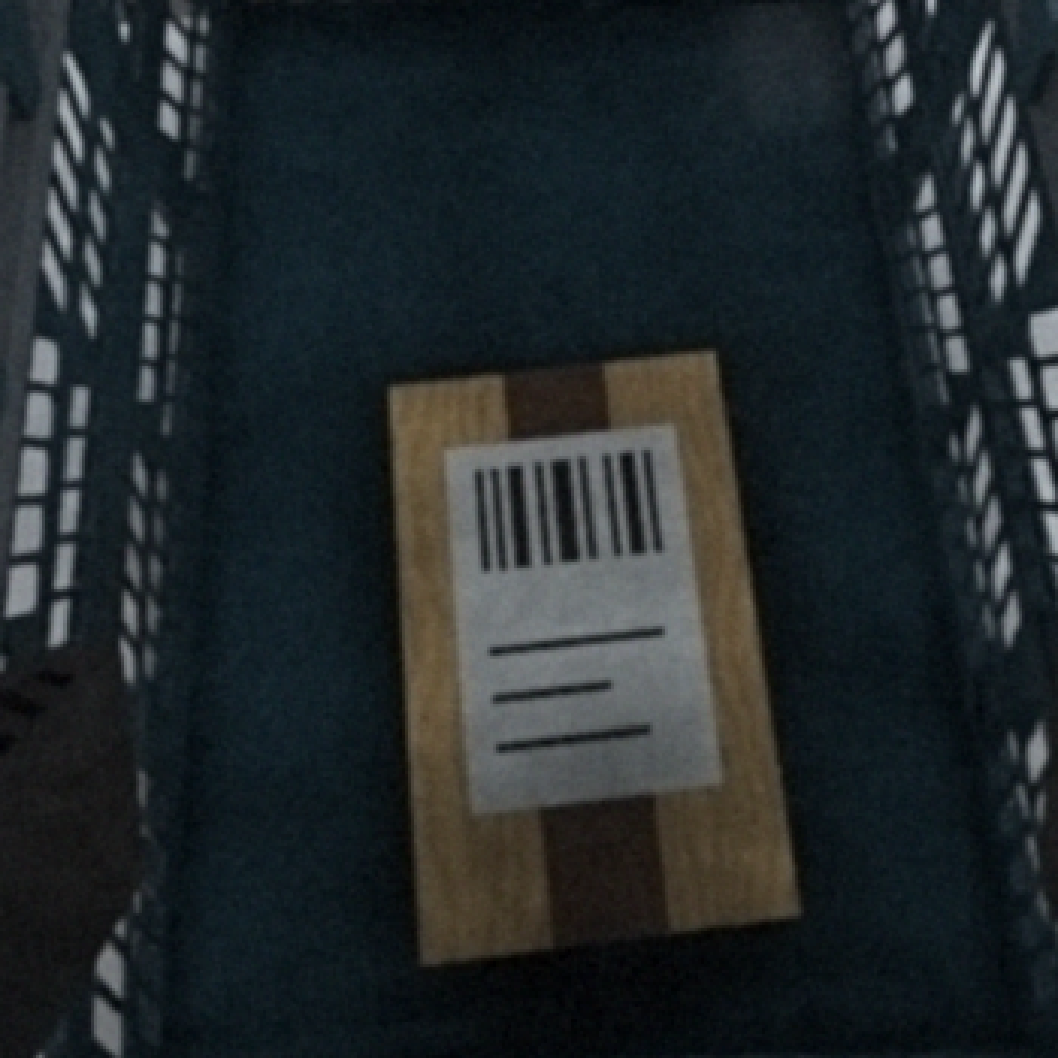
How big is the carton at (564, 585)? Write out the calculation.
Physical span ≈ 13.4 cm
Edge pixels: (537, 372), (611, 939)
Span in pixels = √((611 − 537)² + (939 − 372)²) = 572 px
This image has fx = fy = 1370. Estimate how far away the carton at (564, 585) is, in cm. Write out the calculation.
Distance = focal length × physical span / span in pixels = 1370 × 13.4 / 572 = 32.1 cm
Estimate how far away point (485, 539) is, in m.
0.335
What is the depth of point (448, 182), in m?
0.403
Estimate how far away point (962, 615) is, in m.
0.346
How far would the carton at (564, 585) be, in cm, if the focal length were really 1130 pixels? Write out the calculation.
Distance = focal length × physical span / span in pixels = 1130 × 13.4 / 572 = 26.5 cm
